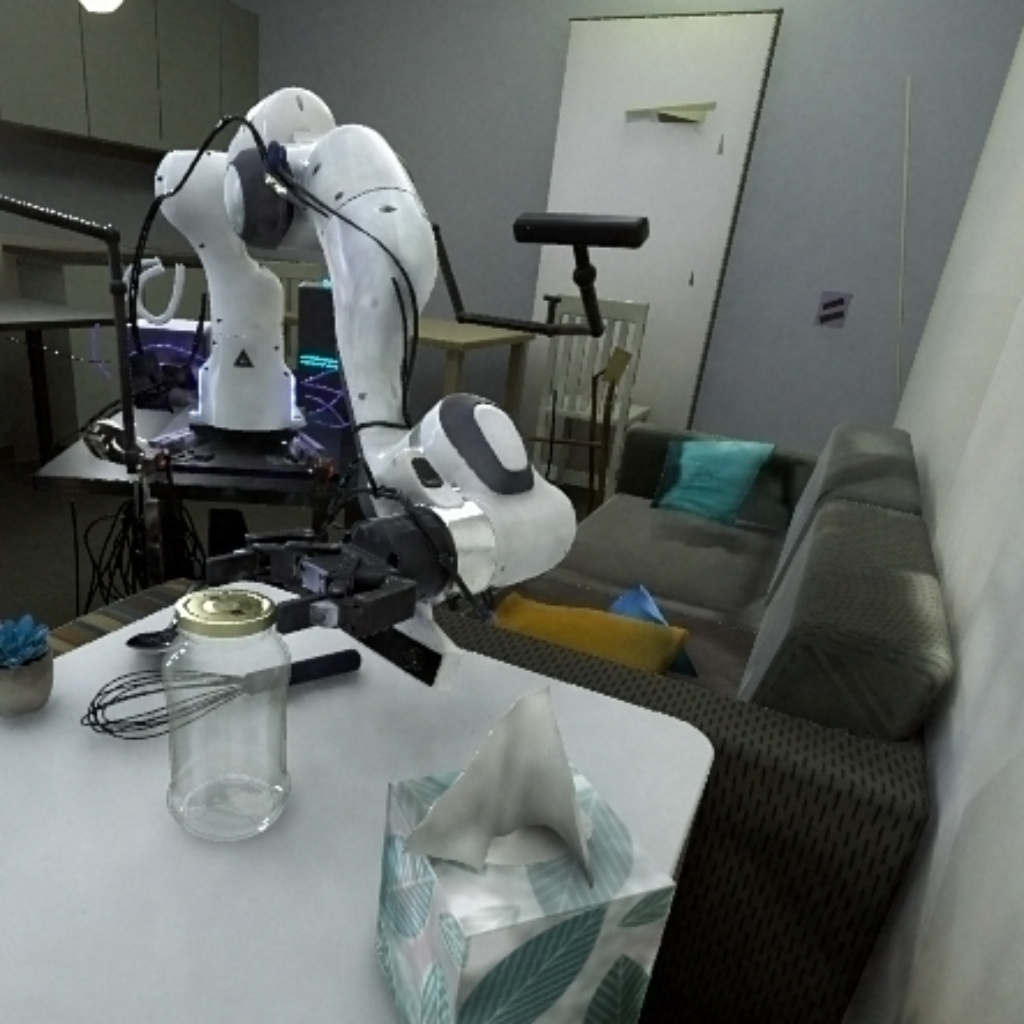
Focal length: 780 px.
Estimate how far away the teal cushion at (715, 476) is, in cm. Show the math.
Physical size ≈ 21.7 cm
Endpoints: (665, 465), (753, 485)
Size in pixels = √((753 - 665)² + (485 - 465)²) = 90 px
Distance = focal length · physical size / size in pixels = 780 · 21.7 / 90 = 188.1 cm
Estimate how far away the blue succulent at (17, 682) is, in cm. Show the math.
Physical size ≈ 8.4 cm
Endpoints: (5, 622), (24, 716)
Size in pixels = √((24 - 5)² + (716 - 622)²) = 96 px
Distance = focal length · physical size / size in pixels = 780 · 8.4 / 96 = 68.2 cm
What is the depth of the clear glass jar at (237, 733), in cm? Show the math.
Physical size ≈ 7.9 cm
Endpoints: (169, 733), (286, 733)
Size in pixels = 286 - 169 = 117 px
Distance = focal length · physical size / size in pixels = 780 · 7.9 / 117 = 52.7 cm
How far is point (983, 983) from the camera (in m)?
0.519
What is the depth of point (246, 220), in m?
0.839
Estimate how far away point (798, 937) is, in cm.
85.4
